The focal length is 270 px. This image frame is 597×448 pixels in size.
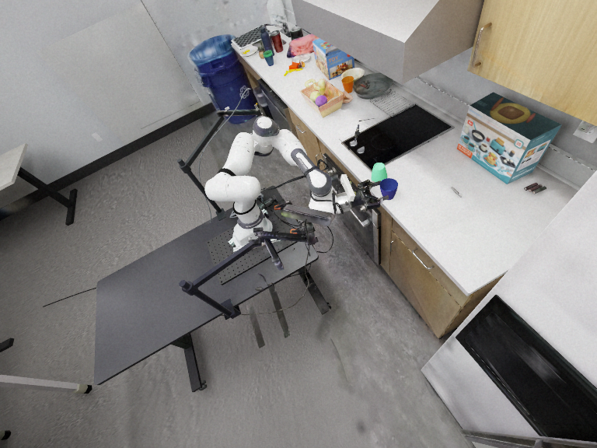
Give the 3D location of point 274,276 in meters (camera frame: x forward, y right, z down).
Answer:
(1.326, -0.120, 0.257)

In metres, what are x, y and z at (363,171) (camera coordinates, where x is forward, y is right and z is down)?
(1.384, 0.332, -0.268)

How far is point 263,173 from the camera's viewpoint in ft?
9.474

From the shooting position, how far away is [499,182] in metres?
1.157

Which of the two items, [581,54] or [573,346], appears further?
[581,54]

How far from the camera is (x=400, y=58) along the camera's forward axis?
73.0 cm

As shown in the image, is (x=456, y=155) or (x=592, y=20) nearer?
(x=592, y=20)

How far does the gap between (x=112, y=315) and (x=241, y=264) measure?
0.754m

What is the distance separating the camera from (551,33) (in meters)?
0.608

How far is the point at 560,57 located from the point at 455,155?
698mm

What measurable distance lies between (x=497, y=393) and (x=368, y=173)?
3.206 ft

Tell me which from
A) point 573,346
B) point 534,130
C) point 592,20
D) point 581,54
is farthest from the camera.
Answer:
point 534,130

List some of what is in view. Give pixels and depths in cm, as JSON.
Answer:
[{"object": "blue cup", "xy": [386, 183], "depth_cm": 124.1}, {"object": "toy kitchen set box", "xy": [508, 136], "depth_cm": 102.6}, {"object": "oven door", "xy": [370, 243], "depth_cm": 174.5}]

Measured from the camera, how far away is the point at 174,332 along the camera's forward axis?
4.250ft

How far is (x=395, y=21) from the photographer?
72.5cm

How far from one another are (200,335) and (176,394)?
39.0 centimetres

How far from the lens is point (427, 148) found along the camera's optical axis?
4.478ft

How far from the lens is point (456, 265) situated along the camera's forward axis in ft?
3.310
